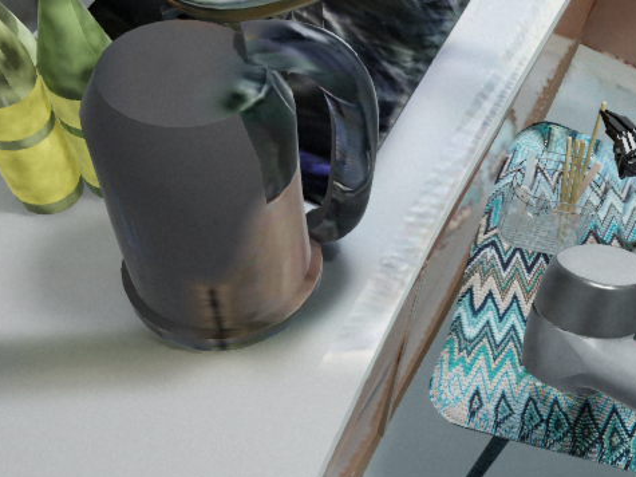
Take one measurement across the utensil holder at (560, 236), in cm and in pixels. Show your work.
Real size ≈ 14.2 cm
Opposite edges: (511, 182), (586, 228)
Size in pixels = √((586 - 511)² + (228 - 182)²) = 88 px
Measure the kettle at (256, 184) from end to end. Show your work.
Real size ≈ 24.4 cm
Opposite edges: (100, 186), (372, 183)
Size in pixels = √((372 - 100)² + (186 - 183)²) = 272 px
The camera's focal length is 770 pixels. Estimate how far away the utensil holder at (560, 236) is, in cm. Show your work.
Depth = focal length · real size / size in pixels = 770 · 14.2 / 88 = 124.2 cm
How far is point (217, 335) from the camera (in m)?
0.757
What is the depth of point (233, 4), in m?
0.769
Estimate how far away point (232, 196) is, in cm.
60.4
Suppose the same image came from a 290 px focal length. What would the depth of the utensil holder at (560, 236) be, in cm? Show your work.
Depth = focal length · real size / size in pixels = 290 · 14.2 / 88 = 46.8 cm
